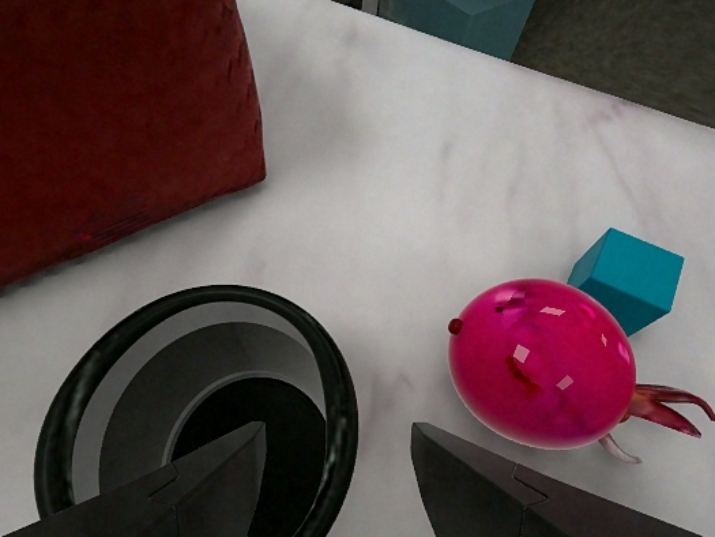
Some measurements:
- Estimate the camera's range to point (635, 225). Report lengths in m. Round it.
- Its depth is about 0.30 meters.
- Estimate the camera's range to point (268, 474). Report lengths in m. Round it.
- Its depth is about 0.19 meters.
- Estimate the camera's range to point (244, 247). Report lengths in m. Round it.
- Its depth is about 0.26 meters.
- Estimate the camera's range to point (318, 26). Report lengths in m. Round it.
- Its depth is about 0.42 meters.
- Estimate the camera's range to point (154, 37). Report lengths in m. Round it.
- Its depth is about 0.17 meters.
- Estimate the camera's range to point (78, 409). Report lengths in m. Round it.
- Its depth is about 0.11 meters.
